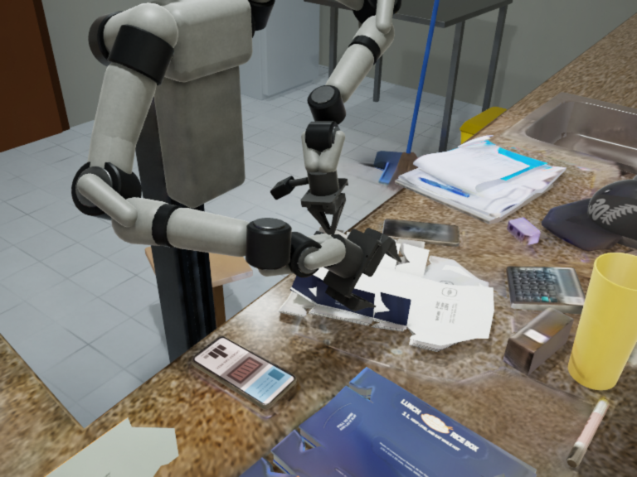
Farther one, point (x=206, y=72) or the black cap located at (x=619, y=211)?
A: the black cap located at (x=619, y=211)
B: point (x=206, y=72)
=> A
Pick the farther one: the phone located at (x=257, y=372) or the calculator located at (x=533, y=282).
A: the phone
B: the calculator
=> B
The calculator located at (x=533, y=282) is how far from the phone located at (x=257, y=372)?
A: 57.2 centimeters
B: 94.6 centimeters
=> A
From where this photo was taken, how far away is the yellow tumbler located at (x=615, y=281)?
A: 93.7 centimeters
B: 154.3 centimeters
=> A
